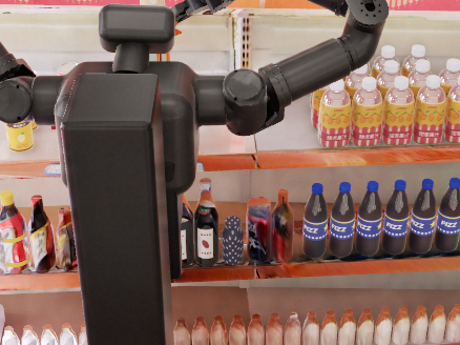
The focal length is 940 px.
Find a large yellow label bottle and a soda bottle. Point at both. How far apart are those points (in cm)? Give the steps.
Large yellow label bottle: at (425, 130), depth ≈ 230.5 cm
Soda bottle: at (367, 247), depth ≈ 249.5 cm
Gap in the image plane ≈ 33.1 cm
Depth gap = 249.5 - 230.5 = 19.0 cm
Total distance = √(gap in the image plane² + depth gap²) = √(33.1² + 19.0²) = 38.2 cm
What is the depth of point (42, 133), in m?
2.355
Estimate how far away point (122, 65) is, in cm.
181.2
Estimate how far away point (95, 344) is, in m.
1.772
